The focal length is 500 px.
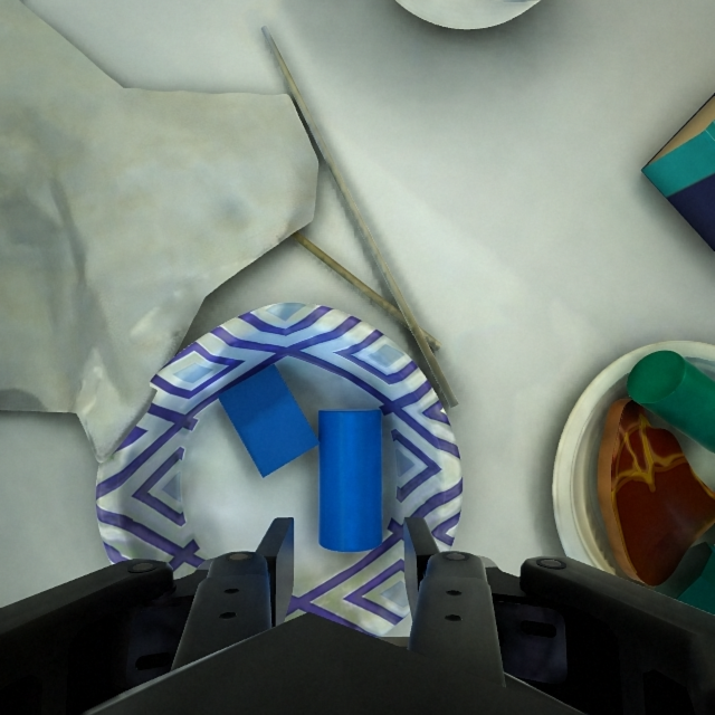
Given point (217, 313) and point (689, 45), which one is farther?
point (689, 45)

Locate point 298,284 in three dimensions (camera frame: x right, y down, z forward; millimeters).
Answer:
(-29, -36, 248)

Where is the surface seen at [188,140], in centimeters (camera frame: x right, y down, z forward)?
(-7.8, -10.0, 23.0)

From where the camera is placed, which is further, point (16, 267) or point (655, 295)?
point (655, 295)

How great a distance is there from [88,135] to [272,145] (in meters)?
0.082

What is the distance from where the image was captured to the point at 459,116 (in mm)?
266

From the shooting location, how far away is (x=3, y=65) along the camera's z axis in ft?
0.755

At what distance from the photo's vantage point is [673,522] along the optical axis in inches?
9.89

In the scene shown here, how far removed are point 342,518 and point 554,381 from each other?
135 mm

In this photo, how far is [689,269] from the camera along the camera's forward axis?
0.281 m

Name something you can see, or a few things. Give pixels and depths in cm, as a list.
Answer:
- round green block (673, 383): 22.9 cm
- small blue block (246, 402): 22.3 cm
- wooden skewer (351, 280): 24.8 cm
- wooden chopstick (289, 80): 24.9 cm
- long blue block (354, 438): 21.6 cm

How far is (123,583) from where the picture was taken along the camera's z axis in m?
0.093

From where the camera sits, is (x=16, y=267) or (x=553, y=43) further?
(x=553, y=43)

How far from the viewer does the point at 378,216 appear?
0.841ft

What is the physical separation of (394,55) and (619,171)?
139 millimetres

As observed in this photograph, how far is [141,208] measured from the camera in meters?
0.221

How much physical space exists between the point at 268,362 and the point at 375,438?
6.0cm

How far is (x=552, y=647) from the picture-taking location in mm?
95
